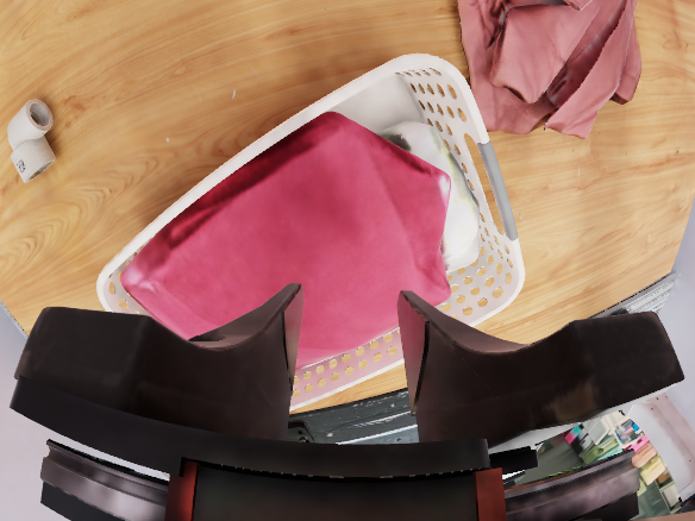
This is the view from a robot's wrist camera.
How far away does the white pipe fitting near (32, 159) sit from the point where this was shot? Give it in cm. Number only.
16.8
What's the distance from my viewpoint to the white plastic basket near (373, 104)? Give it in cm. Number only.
22.9
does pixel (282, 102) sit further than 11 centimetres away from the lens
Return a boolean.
true
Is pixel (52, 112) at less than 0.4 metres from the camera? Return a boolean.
true
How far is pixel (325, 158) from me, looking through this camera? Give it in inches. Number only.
6.5
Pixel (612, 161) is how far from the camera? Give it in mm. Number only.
284
